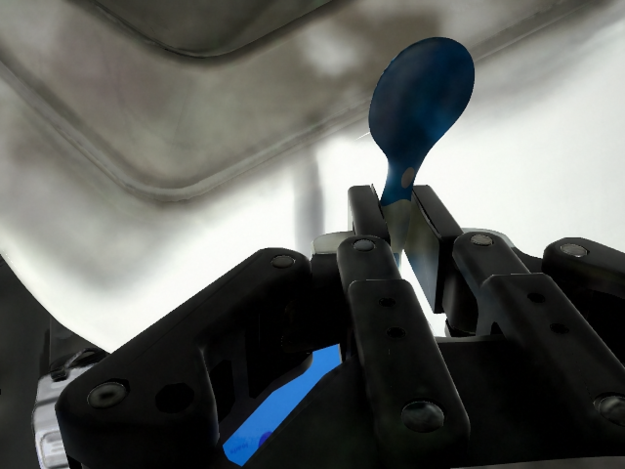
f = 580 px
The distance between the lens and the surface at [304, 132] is 28.2cm.
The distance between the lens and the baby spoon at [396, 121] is 13.7cm.
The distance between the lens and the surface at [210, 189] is 28.7cm.
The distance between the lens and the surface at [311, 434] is 8.2cm.
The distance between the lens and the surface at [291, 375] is 12.5cm.
